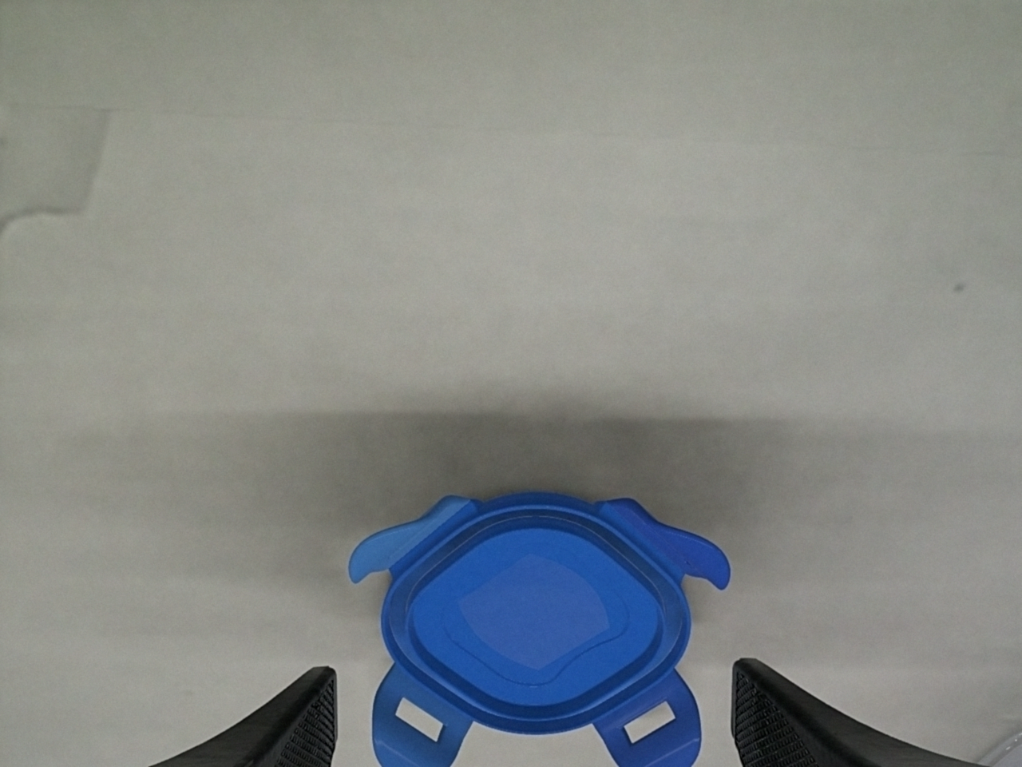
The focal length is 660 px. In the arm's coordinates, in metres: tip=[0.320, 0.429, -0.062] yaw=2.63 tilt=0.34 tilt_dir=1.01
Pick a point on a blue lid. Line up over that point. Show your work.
Blue lid: pixel (561, 652)
Going straight down, the gripper lands at: (533, 620)
Error right in the picture ~ 0.008 m
Error up in the picture ~ -0.013 m
Picture right, in the arm's axes = (cos(yaw), sin(yaw)) = (cos(2.63), sin(2.63)) = (-0.872, 0.490)
Picture up, in the arm's axes = (-sin(yaw), cos(yaw)) = (-0.490, -0.872)
Move = error right * picture right + error up * picture up = 0.008 * (-0.872, 0.490) + (-0.013) * (-0.490, -0.872) = (-0.001, 0.015) m
Target = tip + move = (0.320, 0.429) + (-0.001, 0.015) = (0.319, 0.444) m
Length of the move = sqrt((-0.001)**2 + 0.015**2) = 0.015 m
Lined up already (within 0.02 m)? 0.015 < 0.02, so yes
